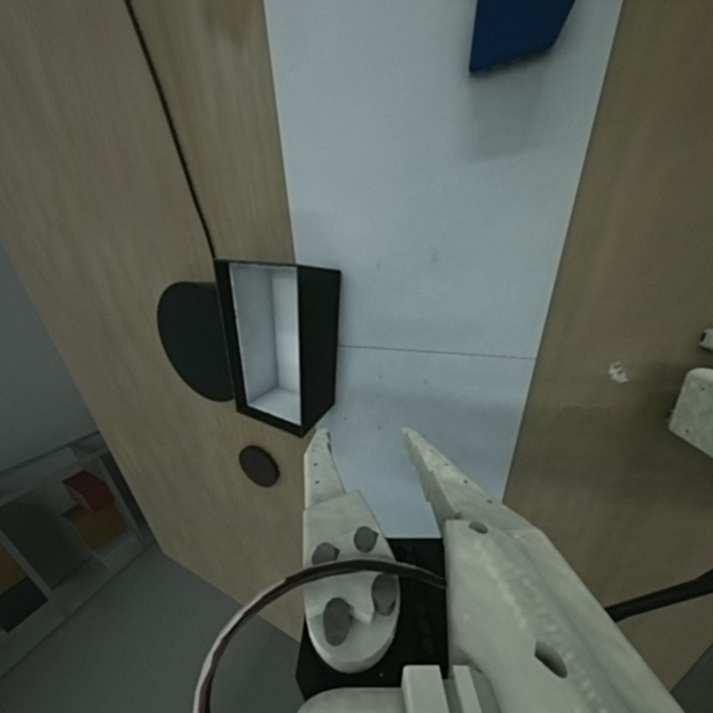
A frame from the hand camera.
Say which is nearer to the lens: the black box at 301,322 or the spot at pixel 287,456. The black box at 301,322, it seems.
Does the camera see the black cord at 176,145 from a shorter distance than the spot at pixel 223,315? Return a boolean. false
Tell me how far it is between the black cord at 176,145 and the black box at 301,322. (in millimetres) It's about 248 mm.
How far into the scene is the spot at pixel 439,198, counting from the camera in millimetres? I'd say 151 mm.
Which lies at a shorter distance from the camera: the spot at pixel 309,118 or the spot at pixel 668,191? The spot at pixel 668,191 is the nearer one.
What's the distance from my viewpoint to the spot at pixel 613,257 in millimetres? 131 mm from the camera.
